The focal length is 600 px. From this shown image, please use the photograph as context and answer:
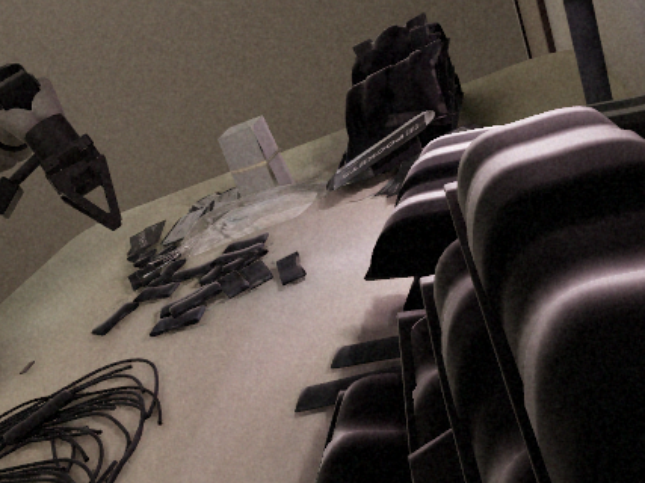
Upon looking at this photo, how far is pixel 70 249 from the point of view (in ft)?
3.445

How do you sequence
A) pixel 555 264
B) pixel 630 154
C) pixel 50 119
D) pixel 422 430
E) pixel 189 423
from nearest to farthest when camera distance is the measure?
pixel 555 264
pixel 630 154
pixel 422 430
pixel 189 423
pixel 50 119

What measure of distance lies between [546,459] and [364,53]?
0.740 m

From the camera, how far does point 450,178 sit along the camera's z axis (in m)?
0.344

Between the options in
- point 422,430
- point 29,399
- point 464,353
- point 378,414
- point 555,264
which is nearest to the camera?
point 555,264

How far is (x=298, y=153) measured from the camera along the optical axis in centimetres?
97.7

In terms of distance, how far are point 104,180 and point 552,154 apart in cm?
60.9

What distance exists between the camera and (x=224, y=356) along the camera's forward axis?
493mm

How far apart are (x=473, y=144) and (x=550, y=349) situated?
0.457 ft

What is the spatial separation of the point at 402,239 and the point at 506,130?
0.351ft

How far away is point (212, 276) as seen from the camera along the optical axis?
642 mm

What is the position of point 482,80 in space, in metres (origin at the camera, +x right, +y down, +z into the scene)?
(0.226, -0.228, 0.902)

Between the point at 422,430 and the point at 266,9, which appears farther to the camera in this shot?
the point at 266,9

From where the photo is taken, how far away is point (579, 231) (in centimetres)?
14.1

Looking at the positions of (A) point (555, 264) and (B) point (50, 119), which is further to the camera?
(B) point (50, 119)

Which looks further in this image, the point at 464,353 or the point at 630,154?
the point at 464,353

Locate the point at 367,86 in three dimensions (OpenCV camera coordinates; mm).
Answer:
(52, -184, 743)

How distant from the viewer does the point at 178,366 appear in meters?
0.510

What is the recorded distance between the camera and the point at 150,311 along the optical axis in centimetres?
64.4

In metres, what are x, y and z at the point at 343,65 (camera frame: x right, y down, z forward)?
(0.081, -0.721, 2.553)

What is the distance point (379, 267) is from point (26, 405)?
42.1 centimetres

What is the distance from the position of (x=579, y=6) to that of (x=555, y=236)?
1.191 feet

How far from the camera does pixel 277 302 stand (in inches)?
21.36
